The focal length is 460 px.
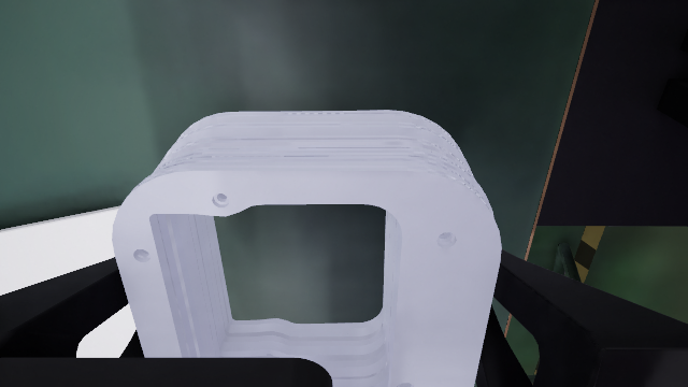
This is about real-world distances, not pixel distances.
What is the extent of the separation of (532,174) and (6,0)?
19.3 centimetres

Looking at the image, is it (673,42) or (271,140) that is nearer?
(271,140)

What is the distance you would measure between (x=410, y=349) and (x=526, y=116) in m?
0.10

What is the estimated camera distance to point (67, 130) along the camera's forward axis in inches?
6.67

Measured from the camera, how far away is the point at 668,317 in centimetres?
7.9

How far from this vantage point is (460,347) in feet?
0.39

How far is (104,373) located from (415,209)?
0.06 metres

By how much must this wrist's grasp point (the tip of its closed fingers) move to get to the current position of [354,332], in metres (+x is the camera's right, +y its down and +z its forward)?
(0.011, 0.032, 0.011)

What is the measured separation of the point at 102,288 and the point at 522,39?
0.477ft

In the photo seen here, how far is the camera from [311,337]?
0.16 m

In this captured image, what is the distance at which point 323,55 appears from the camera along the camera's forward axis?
15.7cm

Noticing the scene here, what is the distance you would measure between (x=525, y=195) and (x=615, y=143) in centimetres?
70.1

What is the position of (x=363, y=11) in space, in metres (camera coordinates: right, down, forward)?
(0.006, -0.059, 0.150)

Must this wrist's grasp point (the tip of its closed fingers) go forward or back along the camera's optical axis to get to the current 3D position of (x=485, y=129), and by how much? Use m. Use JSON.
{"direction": "forward", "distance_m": 0.022}

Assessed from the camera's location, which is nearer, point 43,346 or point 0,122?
point 43,346

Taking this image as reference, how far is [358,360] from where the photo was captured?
0.15 metres

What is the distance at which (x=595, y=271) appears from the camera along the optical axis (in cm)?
123.2

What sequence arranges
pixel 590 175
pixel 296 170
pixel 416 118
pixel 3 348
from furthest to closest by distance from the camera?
pixel 590 175 > pixel 416 118 > pixel 296 170 > pixel 3 348

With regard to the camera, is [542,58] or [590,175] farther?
[590,175]

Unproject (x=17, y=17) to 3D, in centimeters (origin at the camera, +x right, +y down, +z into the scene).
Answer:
(-10.6, -5.7, 14.9)

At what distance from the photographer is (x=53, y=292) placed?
91mm

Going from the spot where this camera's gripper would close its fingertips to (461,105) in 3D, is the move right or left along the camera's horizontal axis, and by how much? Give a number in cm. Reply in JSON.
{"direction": "right", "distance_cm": 5.0}

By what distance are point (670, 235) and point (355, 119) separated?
1.35 meters

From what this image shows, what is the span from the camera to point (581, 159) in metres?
0.79

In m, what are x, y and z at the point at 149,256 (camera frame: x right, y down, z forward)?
(-0.044, 0.014, 0.104)

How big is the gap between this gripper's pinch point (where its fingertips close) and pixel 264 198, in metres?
0.06

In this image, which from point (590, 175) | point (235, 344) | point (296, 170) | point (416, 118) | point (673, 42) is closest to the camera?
point (296, 170)
